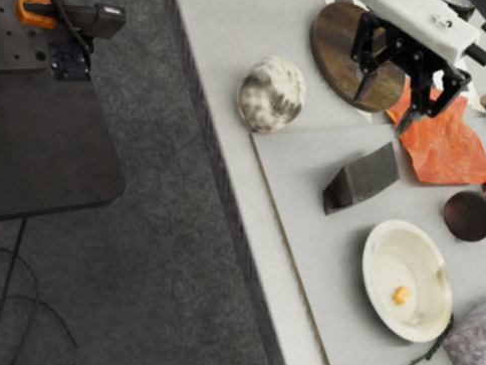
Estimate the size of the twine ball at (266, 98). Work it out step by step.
Physical span ≈ 9.0 cm
Edges: (245, 120), (297, 68)
Span in pixels = √((297 - 245)² + (120 - 68)²) = 74 px
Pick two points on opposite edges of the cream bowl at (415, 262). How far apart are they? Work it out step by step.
Physical span ≈ 15.5 cm
Edges: (391, 220), (421, 341)
Span in pixels = √((421 - 391)² + (341 - 220)²) = 125 px
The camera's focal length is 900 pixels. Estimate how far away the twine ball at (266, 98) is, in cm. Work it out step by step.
Distance = focal length · physical span / span in pixels = 900 · 9.0 / 74 = 109.5 cm
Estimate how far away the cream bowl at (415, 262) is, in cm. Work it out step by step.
Distance = focal length · physical span / span in pixels = 900 · 15.5 / 125 = 111.6 cm
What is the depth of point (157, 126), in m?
1.98
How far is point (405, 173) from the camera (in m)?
1.25
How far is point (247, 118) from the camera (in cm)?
108.1
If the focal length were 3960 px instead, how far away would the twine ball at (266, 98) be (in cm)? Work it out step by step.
Distance = focal length · physical span / span in pixels = 3960 · 9.0 / 74 = 481.6 cm
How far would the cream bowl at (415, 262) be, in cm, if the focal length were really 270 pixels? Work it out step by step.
Distance = focal length · physical span / span in pixels = 270 · 15.5 / 125 = 33.5 cm
